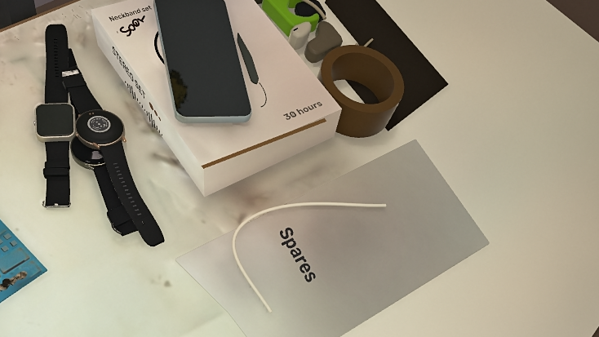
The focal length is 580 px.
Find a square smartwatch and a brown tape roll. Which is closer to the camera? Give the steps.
Square smartwatch: pixel (56, 171), depth ≈ 56.4 cm
Brown tape roll: pixel (381, 81), depth ≈ 70.0 cm
Compare the depths: 56.4 < 70.0
Closer: square smartwatch
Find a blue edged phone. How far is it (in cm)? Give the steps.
Position in the image: (197, 47)
Edge pixels: (164, 64), (237, 49)
Apparent size = √((237 - 164)² + (64 - 49)²) = 75 px
True size ≈ 8.1 cm
Distance from the camera = focal length · true size / apparent size = 580 · 8.1 / 75 = 62.6 cm
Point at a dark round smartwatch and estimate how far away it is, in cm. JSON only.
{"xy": [114, 203], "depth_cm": 56.7}
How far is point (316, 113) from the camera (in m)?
0.622
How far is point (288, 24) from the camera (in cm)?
71.5
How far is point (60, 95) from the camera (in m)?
0.605
